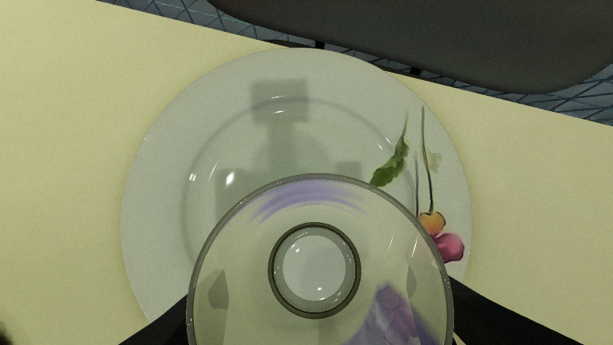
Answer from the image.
### Distance of point (480, 17) from the lens?
1. 81 centimeters 2. 13 centimeters 3. 44 centimeters 4. 24 centimeters
3

### Distance of point (603, 255) from the lens?
1. 26 centimeters 2. 13 centimeters
1

### Distance of point (483, 124) from the lens?
1. 17 centimeters 2. 29 centimeters
2

### Distance of point (77, 124) from the lens?
1. 13 centimeters 2. 3 centimeters 3. 29 centimeters 4. 6 centimeters
3

### Distance of point (262, 109) from the lens?
1. 28 centimeters 2. 39 centimeters
1

